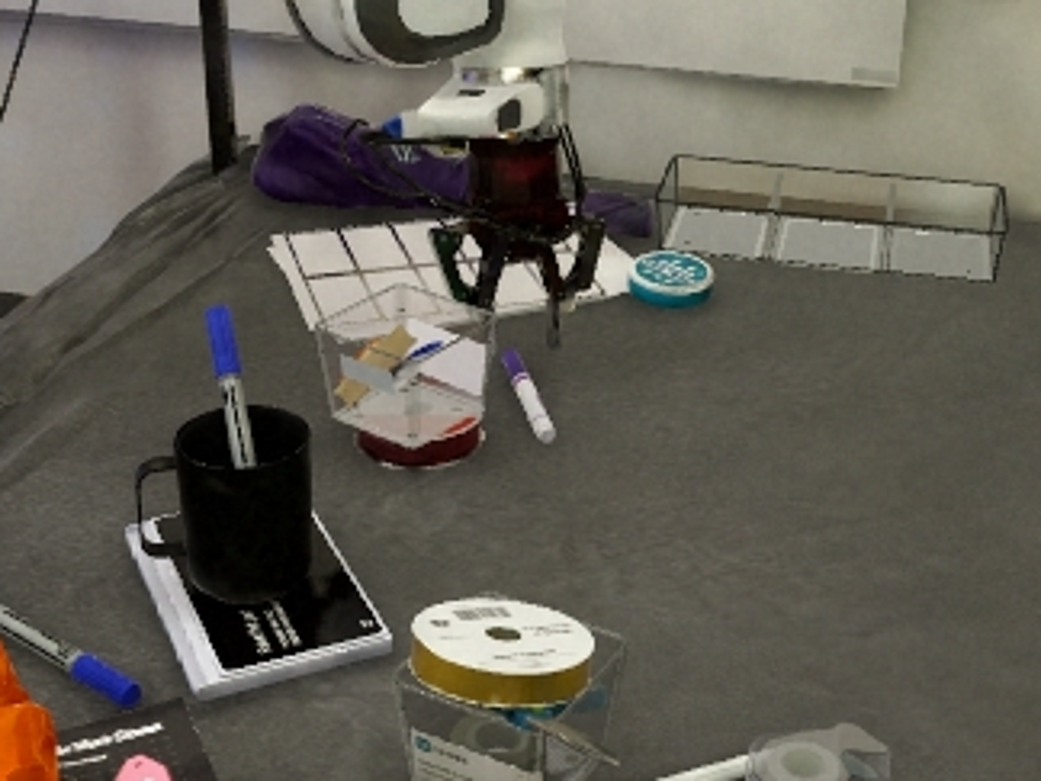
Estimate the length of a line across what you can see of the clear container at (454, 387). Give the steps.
Actual size ~ 13.5 cm
Edge pixels: (315, 334), (484, 391)
Size in the image = sqrt((484 - 315)**2 + (391 - 334)**2) = 178 px
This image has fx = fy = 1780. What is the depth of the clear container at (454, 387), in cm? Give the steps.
Depth = focal length * actual size / size in the image = 1780 * 13.5 / 178 = 135.0 cm
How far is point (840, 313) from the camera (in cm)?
160.6
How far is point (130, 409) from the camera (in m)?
1.39
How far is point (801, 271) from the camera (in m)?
1.69
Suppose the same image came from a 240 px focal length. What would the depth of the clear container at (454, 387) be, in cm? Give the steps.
Depth = focal length * actual size / size in the image = 240 * 13.5 / 178 = 18.2 cm
